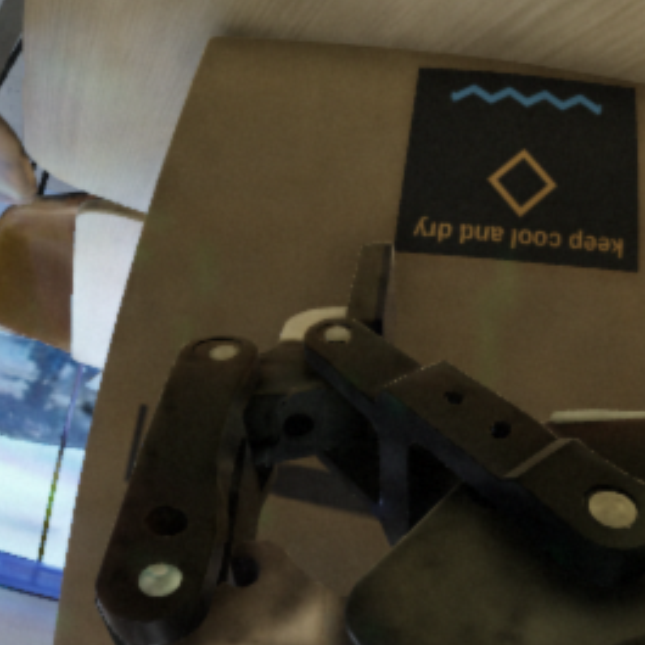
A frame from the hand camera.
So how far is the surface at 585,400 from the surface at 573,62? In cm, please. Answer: 10.4
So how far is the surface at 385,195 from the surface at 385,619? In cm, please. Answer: 14.5
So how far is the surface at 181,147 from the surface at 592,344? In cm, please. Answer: 13.8
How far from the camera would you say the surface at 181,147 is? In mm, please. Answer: 213
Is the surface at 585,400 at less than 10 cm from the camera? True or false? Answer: False.
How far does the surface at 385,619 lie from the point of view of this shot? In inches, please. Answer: 2.7
